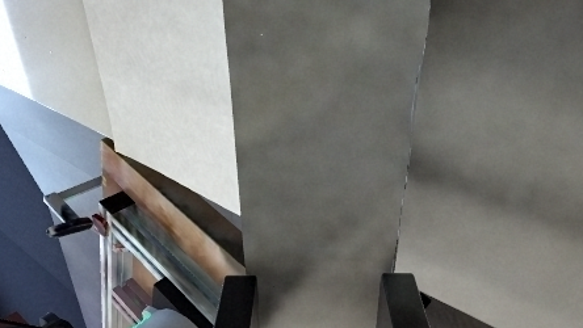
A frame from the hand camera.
distance from camera to the point at (514, 294)?
Options: 36 cm | 19 cm

19 cm

distance from camera to the point at (519, 113)?
Options: 36 cm | 24 cm | 11 cm | 17 cm

17 cm

distance from camera to the point at (282, 4)?
Options: 14 cm | 8 cm

8 cm

distance from camera to the point at (237, 71)?
Options: 4 cm | 8 cm

8 cm

distance from camera to the point at (280, 219)?
Options: 17 cm | 10 cm

10 cm

distance from camera to the point at (324, 87)?
Options: 3 cm | 9 cm | 16 cm | 5 cm

9 cm

What is the distance between the point at (324, 87) and the point at (514, 294), measured point to point?
Options: 15 cm | 8 cm

15 cm

need distance the point at (282, 4) to the point at (457, 169)
Options: 27 cm | 53 cm | 13 cm

13 cm

